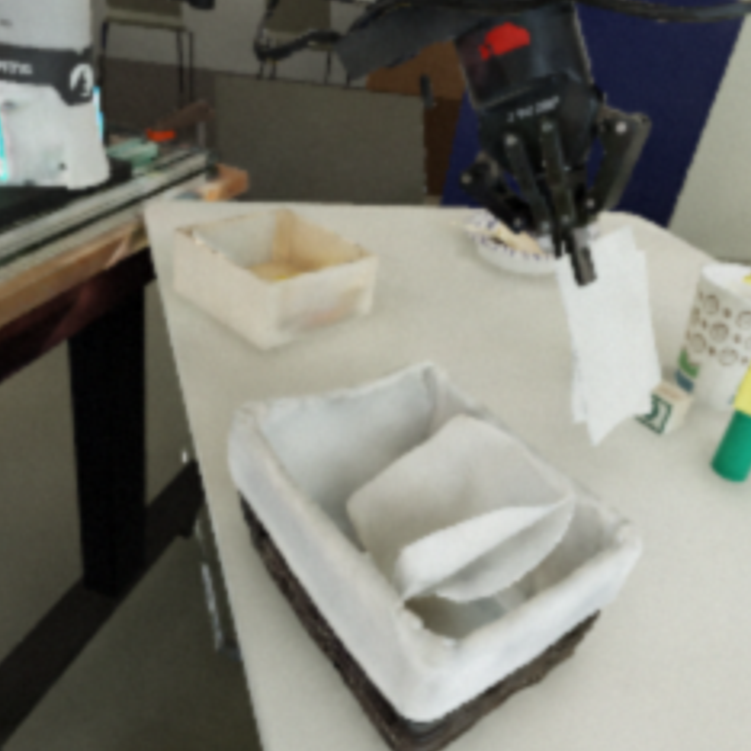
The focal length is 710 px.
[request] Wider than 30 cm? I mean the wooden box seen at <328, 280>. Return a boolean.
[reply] false
